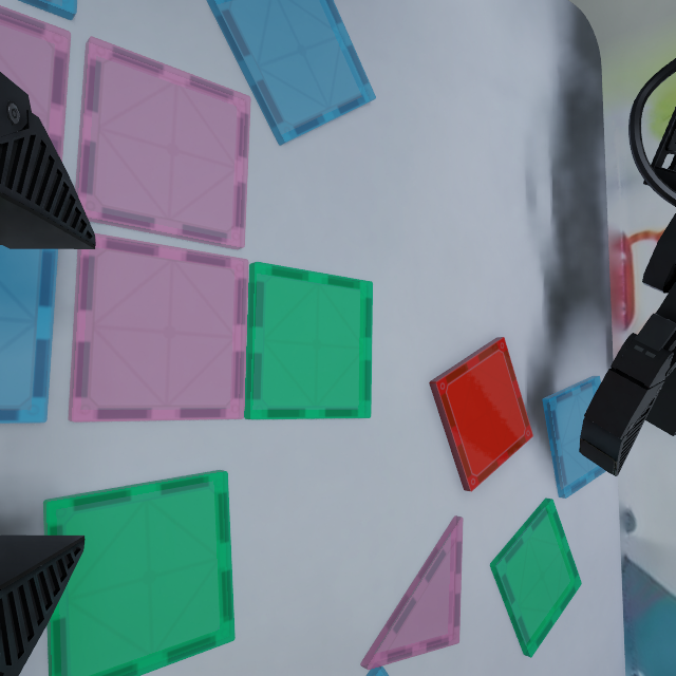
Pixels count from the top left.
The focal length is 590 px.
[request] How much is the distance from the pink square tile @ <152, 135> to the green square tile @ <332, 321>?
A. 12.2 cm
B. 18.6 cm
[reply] A. 12.2 cm
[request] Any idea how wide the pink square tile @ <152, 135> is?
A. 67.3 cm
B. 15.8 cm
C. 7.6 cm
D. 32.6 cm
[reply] C. 7.6 cm
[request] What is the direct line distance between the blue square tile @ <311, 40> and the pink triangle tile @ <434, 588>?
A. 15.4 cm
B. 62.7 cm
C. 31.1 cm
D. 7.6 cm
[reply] C. 31.1 cm
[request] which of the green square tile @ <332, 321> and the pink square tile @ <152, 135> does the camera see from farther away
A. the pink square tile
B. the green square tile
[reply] B. the green square tile
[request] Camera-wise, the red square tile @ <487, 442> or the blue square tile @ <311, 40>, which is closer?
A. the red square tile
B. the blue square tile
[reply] B. the blue square tile
